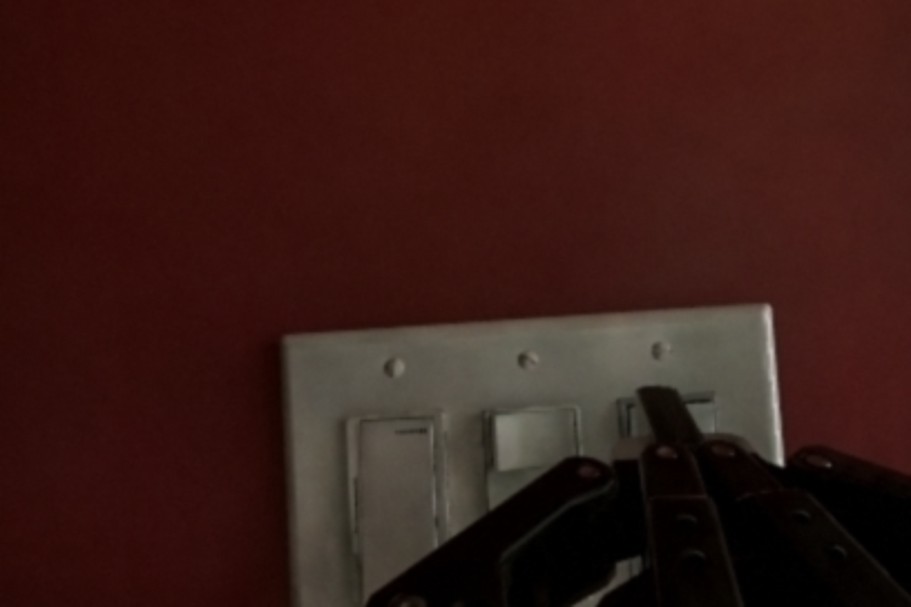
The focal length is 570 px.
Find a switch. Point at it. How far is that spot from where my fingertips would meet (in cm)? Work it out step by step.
Where the fingertips would meet: pixel (654, 415), depth ≈ 17.2 cm
Switch: pixel (525, 431), depth ≈ 18.8 cm
Forward = object depth − fingertip depth = 18.8 − 17.2 = 1.6 cm
Right of the fingertips ≈ -3.9 cm
Down from the fingertips ≈ 0.8 cm
Distance = √(forward² + right² + down²) = √(1.6² + (-3.9)² + 0.8²) = 4.3 cm
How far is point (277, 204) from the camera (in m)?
0.203
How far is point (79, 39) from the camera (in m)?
0.206
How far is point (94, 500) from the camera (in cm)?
19.9
